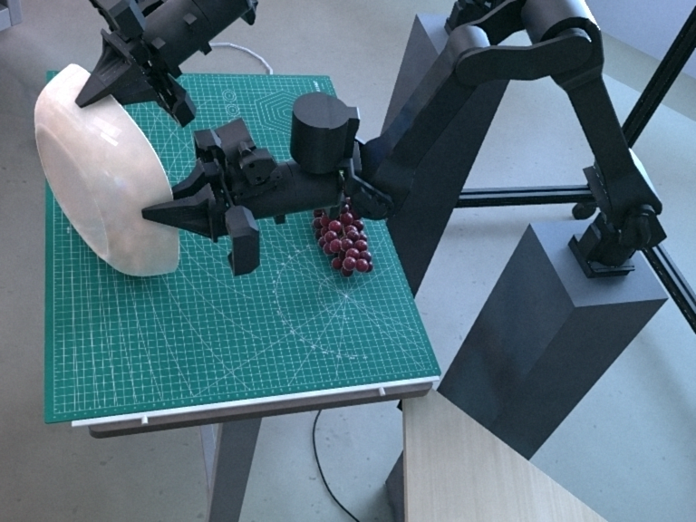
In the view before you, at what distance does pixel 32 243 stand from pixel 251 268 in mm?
1276

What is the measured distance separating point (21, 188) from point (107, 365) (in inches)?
50.65

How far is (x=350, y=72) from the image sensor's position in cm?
254.5

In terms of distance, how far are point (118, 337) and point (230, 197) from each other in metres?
0.217

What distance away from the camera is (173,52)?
74.1 cm

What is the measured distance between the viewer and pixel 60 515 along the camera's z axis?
139.1 centimetres

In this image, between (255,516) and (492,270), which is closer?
(255,516)

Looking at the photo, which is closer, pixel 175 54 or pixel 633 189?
pixel 175 54

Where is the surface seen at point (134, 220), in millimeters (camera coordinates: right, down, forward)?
(-219, -41, 745)

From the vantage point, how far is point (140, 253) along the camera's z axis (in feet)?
2.572

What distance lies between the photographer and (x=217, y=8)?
74.8 cm

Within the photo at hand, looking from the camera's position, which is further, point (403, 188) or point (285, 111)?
point (285, 111)

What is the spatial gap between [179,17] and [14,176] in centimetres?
138.6

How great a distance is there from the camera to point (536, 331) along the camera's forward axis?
0.963m

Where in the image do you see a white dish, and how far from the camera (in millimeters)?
[116,174], 719 millimeters

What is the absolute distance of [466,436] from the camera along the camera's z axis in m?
0.875

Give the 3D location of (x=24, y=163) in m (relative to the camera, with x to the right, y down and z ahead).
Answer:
(-0.873, -0.263, 1.961)

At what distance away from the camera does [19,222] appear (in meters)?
1.828
